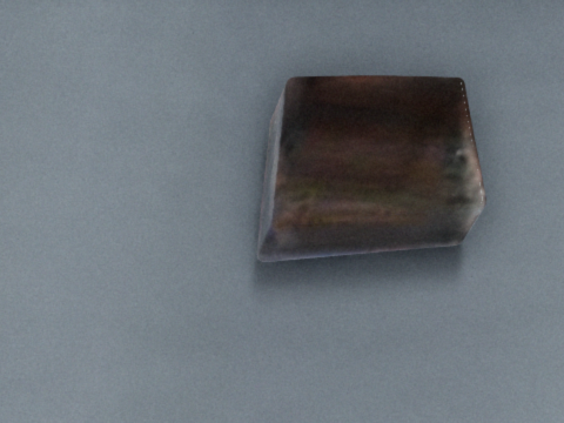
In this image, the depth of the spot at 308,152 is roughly 369 millimetres.
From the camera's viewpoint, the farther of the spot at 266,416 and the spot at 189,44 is the spot at 189,44.
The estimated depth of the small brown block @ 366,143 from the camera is 369 millimetres.
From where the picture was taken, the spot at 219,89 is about 401 millimetres away.
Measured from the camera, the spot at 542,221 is 376 millimetres away.
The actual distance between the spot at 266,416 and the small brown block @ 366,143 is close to 70 millimetres.
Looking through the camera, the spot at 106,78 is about 404 millimetres away.
